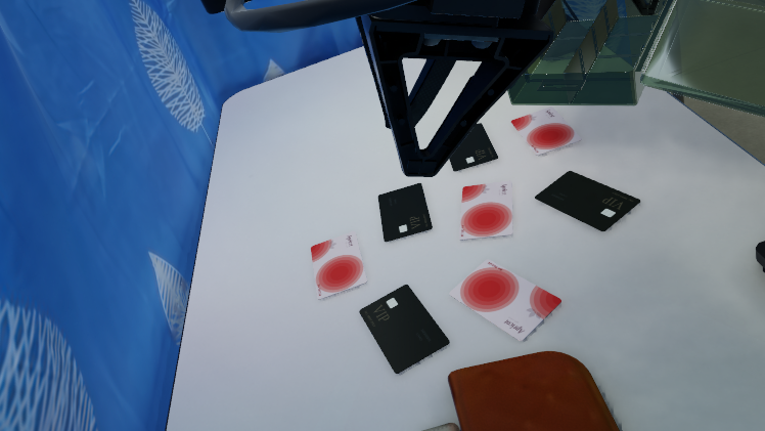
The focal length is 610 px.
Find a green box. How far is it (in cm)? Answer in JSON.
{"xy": [736, 68], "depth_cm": 55.9}
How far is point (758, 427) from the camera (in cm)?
38.9
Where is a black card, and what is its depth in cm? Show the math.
Location: (400, 324)
Edges: (377, 342), (428, 312)
Size in pixels = sqrt((428 - 377)^2 + (342 - 312)^2) = 59 px
Real size ≈ 5.4 cm
Distance = focal length * real size / size in pixels = 610 * 5.4 / 59 = 55.8 cm
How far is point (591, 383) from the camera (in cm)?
43.3
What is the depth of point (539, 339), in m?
0.495
